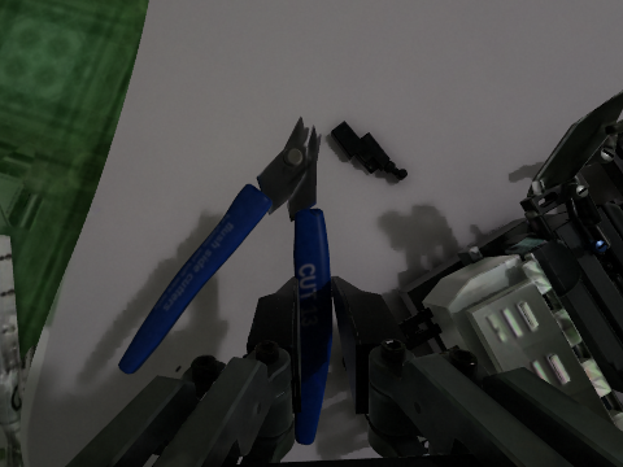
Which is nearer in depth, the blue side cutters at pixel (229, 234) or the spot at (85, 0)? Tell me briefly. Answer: Looks like the blue side cutters at pixel (229, 234).
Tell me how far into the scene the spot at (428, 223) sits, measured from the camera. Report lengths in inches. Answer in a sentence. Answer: That's 8.5 inches.
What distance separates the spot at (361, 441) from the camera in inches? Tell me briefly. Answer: Roughly 7.8 inches from the viewpoint.
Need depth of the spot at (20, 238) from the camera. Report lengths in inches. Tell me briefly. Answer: Around 18.2 inches.
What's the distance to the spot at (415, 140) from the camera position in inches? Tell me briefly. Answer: Roughly 8.8 inches.
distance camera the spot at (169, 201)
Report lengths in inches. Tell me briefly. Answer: Estimated at 8.4 inches.
